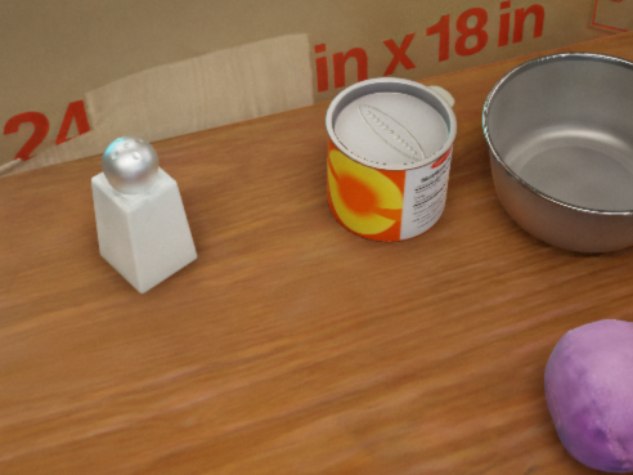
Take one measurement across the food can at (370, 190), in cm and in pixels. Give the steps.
True span ≈ 6.2 cm
Edge pixels: (326, 187), (446, 196)
Span in the image = √((446 - 326)² + (196 - 187)²) = 120 px
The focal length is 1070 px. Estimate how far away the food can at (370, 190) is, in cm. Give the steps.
Depth = focal length × true span / span in the image = 1070 × 6.2 / 120 = 55.3 cm
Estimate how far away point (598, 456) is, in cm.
45.9
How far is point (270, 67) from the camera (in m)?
0.62
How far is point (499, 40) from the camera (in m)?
0.68
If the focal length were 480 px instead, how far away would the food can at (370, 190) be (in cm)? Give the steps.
Depth = focal length × true span / span in the image = 480 × 6.2 / 120 = 24.8 cm
